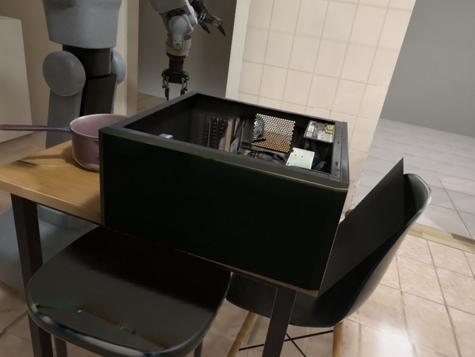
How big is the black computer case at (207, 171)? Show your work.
Actual span ≈ 40.3 cm
Opposite edges: (98, 140), (342, 210)
Span in the image = √((342 - 98)² + (210 - 140)²) = 254 px
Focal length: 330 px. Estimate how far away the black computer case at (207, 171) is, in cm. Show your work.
Distance = focal length · actual span / span in the image = 330 · 40.3 / 254 = 52.4 cm
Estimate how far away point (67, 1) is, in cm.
101.3
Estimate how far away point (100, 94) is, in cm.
120.7
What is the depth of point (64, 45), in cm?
112.0
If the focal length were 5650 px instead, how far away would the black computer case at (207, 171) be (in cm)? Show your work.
Distance = focal length · actual span / span in the image = 5650 · 40.3 / 254 = 896.4 cm
